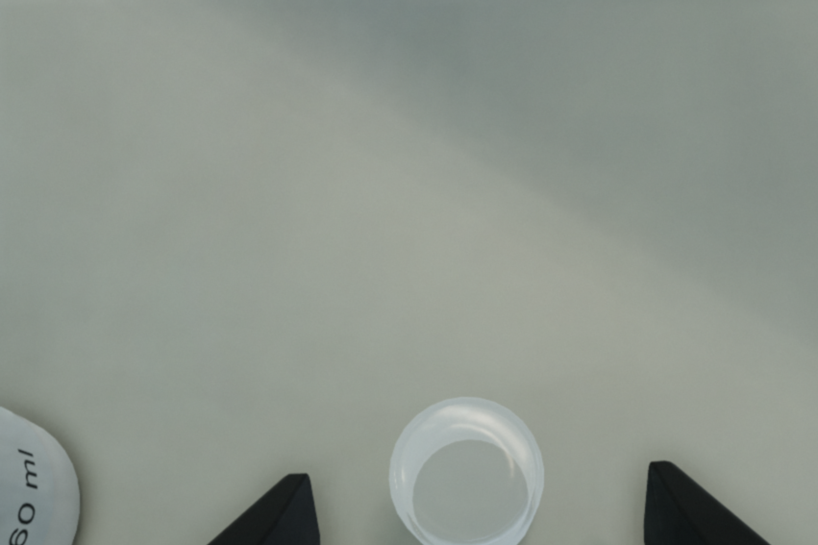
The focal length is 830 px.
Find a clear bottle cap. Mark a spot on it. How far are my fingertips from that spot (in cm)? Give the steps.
Where the fingertips would meet: pixel (480, 501), depth ≈ 11.8 cm
Clear bottle cap: pixel (473, 515), depth ≈ 11.1 cm
Ahead = object depth - fingertip depth = 11.1 - 11.8 = -0.7 cm
Right of the fingertips ≈ -0.1 cm
Down from the fingertips ≈ 0.0 cm
Straight-line distance = √(ahead² + right² + down²) = √((-0.7)² + (-0.1)² + 0.0²) = 0.7 cm
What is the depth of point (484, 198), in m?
0.158
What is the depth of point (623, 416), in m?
0.143
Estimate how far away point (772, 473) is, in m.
0.140
